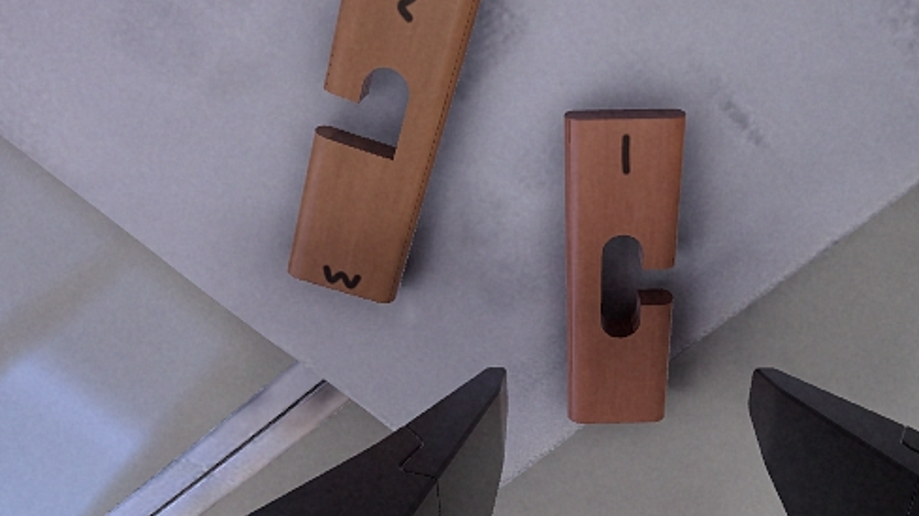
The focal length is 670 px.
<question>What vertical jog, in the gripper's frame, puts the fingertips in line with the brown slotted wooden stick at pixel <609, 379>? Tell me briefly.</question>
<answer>Go 29 mm down.</answer>
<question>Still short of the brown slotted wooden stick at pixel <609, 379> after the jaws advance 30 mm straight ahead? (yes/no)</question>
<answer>yes</answer>
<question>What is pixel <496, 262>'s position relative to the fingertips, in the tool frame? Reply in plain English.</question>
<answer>To get to pixel <496, 262>: 31 mm left, 3 mm up and 50 mm forward.</answer>
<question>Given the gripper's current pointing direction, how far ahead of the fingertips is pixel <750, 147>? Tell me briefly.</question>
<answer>50 mm ahead.</answer>
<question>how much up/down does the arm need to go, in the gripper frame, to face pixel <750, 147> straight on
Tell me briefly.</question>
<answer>You need 35 mm up.</answer>
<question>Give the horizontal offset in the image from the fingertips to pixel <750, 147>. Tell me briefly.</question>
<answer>That's 33 mm right.</answer>
